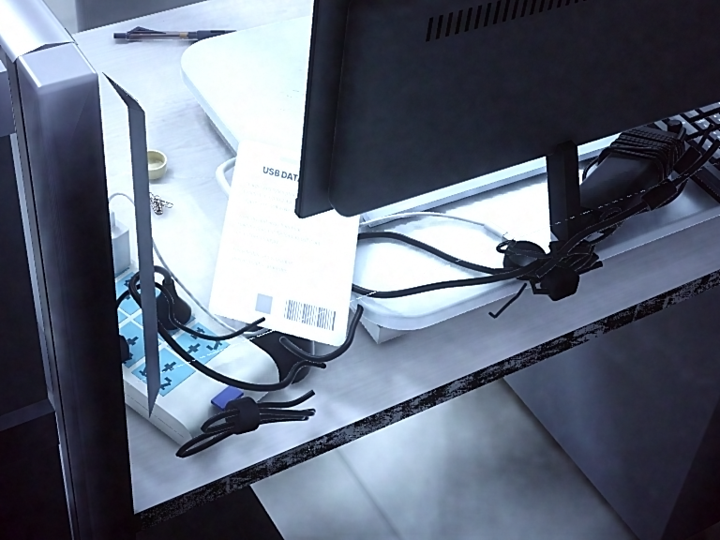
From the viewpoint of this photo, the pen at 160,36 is 1412 mm away.
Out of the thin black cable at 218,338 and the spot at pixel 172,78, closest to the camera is the thin black cable at 218,338.
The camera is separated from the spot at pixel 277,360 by 1073 mm.
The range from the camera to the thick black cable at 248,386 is 985 mm.
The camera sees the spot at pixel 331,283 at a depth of 1086 mm.
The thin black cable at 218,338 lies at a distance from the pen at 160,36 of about 493 mm.
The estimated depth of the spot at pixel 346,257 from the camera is 1100 mm.
